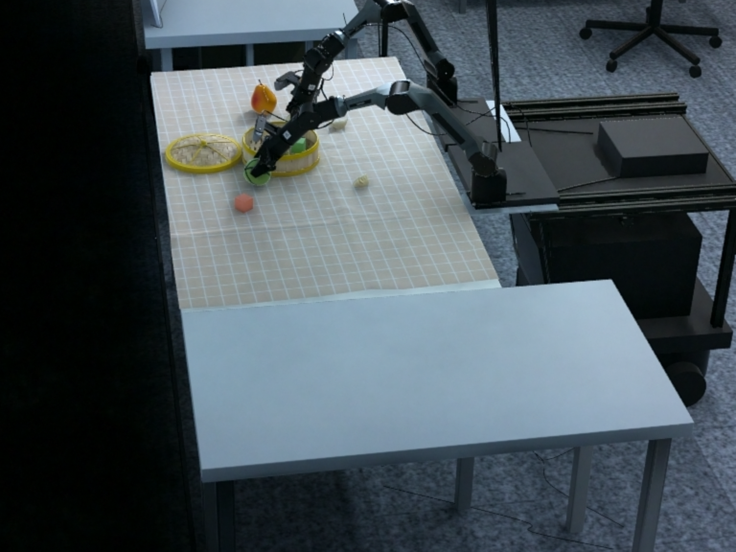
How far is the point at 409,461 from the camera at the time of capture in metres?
3.23

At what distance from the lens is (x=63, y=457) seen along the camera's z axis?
14.227 feet

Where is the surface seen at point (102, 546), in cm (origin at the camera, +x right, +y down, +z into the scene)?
(-70.9, 72.1, 402.6)

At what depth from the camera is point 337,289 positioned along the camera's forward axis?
373.5 centimetres

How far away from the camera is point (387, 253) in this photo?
12.757ft

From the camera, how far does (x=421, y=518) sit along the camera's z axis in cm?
414.8

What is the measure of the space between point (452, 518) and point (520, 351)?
799 millimetres

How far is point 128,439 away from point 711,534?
1.68 m

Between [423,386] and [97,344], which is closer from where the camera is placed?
[423,386]

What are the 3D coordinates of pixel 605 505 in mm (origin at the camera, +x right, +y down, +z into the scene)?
(661, 640, 4212)

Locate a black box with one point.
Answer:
(650, 143)

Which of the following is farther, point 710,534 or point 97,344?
point 97,344

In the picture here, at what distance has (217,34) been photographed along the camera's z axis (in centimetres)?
511.3

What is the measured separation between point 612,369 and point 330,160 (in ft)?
3.92

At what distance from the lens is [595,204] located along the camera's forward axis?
4153 mm

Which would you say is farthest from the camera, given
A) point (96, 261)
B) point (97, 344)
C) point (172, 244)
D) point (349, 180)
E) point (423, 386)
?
point (96, 261)

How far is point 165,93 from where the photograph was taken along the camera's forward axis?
4659 millimetres

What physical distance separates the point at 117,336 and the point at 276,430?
67.43 inches

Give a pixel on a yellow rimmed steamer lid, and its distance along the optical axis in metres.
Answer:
[207, 160], 4.243 metres
